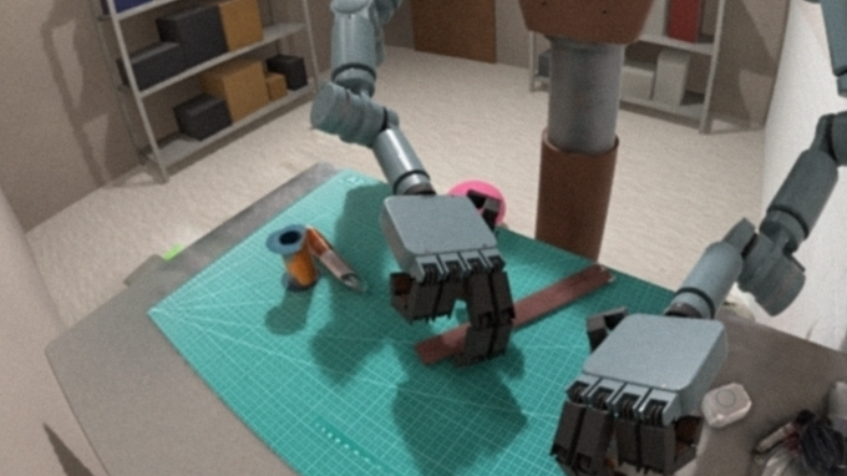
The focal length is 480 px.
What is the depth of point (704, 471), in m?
0.349
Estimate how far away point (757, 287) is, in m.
0.416
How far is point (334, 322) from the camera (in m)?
0.577
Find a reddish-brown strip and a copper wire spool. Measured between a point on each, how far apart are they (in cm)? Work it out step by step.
Reddish-brown strip: at (546, 299), depth ≈ 56.6 cm
Copper wire spool: at (293, 237), depth ≈ 62.8 cm
Difference in the image plane ≈ 33.5 cm
Depth difference = 62.8 - 56.6 = 6.2 cm
Straight-line distance = √(difference in the image plane² + depth difference²) = √(33.5² + 6.2²) = 34.1 cm
